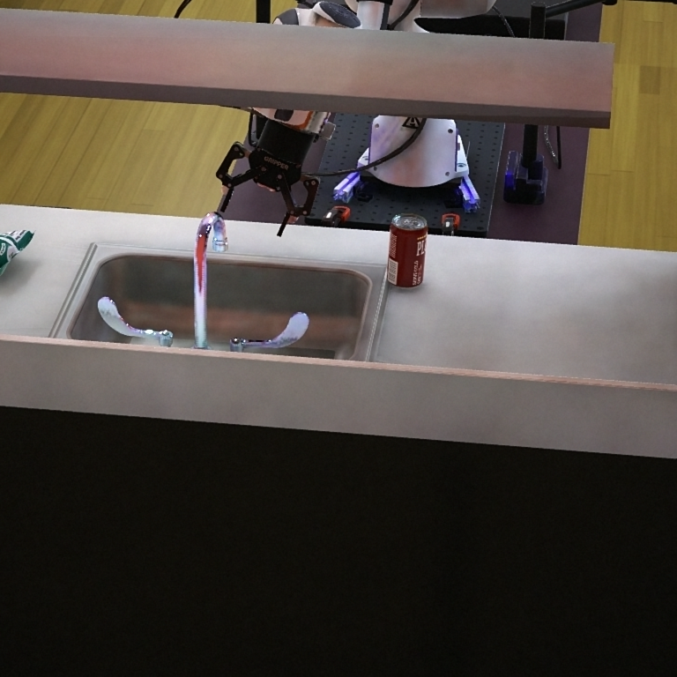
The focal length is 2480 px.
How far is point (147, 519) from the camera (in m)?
3.530
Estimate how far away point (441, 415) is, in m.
3.394
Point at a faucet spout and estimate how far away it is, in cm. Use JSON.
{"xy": [213, 220], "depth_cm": 345.2}
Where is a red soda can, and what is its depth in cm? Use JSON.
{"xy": [405, 273], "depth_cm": 377.2}
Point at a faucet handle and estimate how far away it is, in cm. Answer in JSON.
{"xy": [285, 339], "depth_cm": 350.7}
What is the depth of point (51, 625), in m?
3.640
